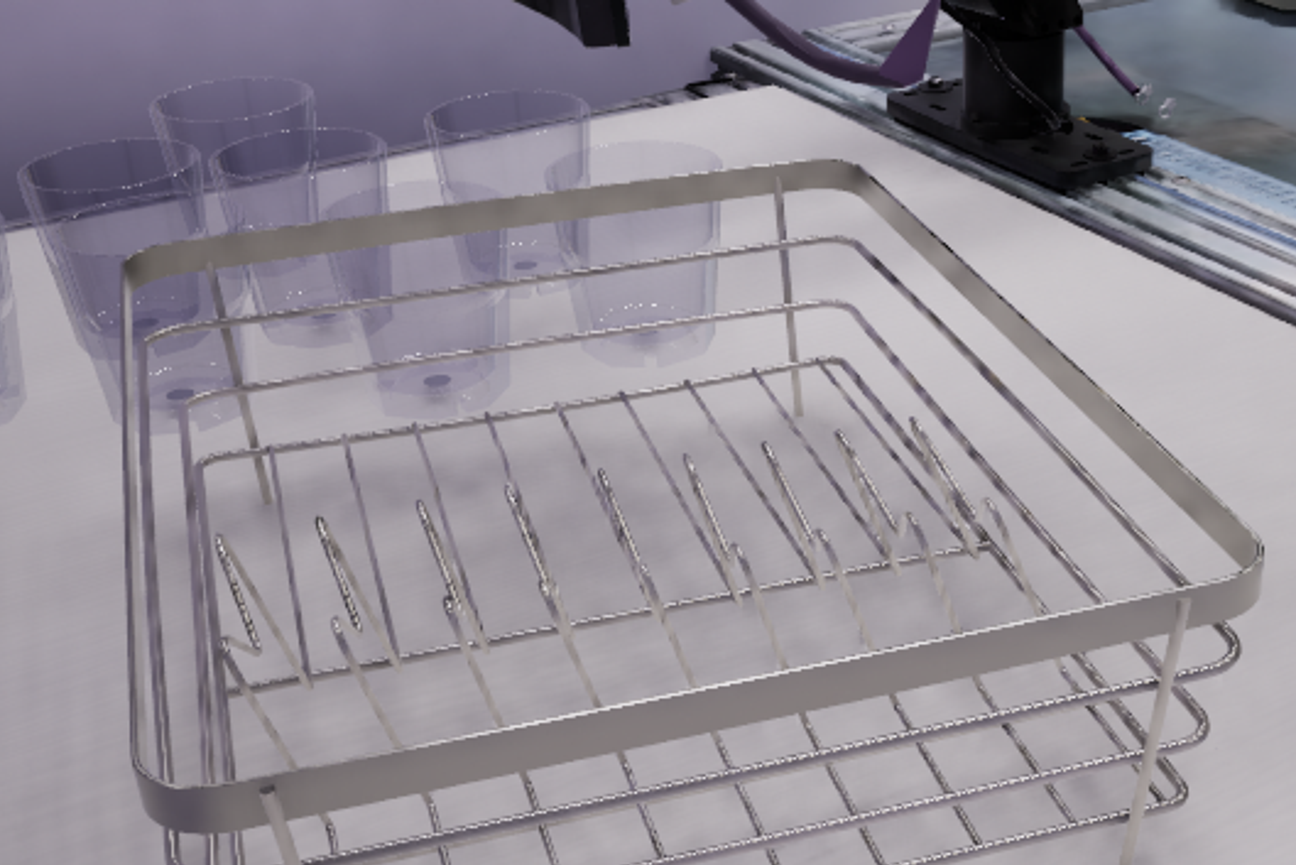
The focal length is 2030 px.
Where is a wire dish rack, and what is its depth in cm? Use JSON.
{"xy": [182, 804], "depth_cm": 48.3}
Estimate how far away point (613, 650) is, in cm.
74.8
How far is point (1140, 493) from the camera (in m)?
0.851
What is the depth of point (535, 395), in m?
0.950
